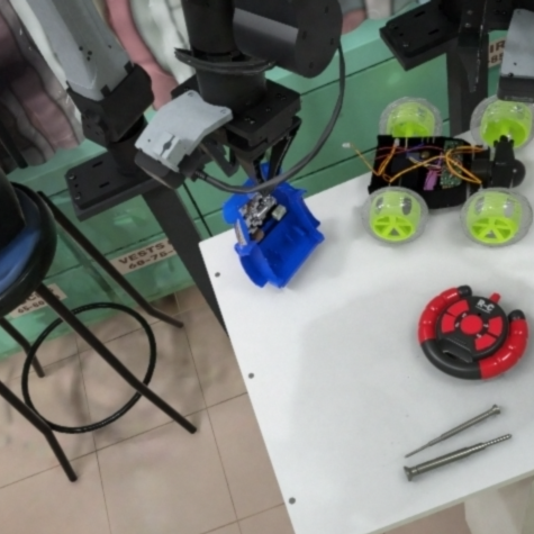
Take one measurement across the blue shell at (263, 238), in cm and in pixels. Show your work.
Real size ≈ 10.4 cm
Edges: (234, 248), (319, 220)
Size in pixels = √((319 − 234)² + (248 − 220)²) = 89 px
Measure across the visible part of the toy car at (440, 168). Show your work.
Real size ≈ 16.3 cm
Edges: (373, 166), (525, 172)
Size in pixels = √((525 − 373)² + (172 − 166)²) = 152 px
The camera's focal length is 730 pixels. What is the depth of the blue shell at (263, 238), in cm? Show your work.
Depth = focal length × real size ÷ size in pixels = 730 × 10.4 ÷ 89 = 85.3 cm
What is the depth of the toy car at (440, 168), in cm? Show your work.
Depth = focal length × real size ÷ size in pixels = 730 × 16.3 ÷ 152 = 78.3 cm
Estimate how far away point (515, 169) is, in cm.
75.6
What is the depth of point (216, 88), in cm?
59.7
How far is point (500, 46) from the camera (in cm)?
164.8
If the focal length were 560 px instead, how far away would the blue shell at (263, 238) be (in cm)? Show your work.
Depth = focal length × real size ÷ size in pixels = 560 × 10.4 ÷ 89 = 65.4 cm
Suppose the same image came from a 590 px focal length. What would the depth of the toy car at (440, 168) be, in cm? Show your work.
Depth = focal length × real size ÷ size in pixels = 590 × 16.3 ÷ 152 = 63.3 cm
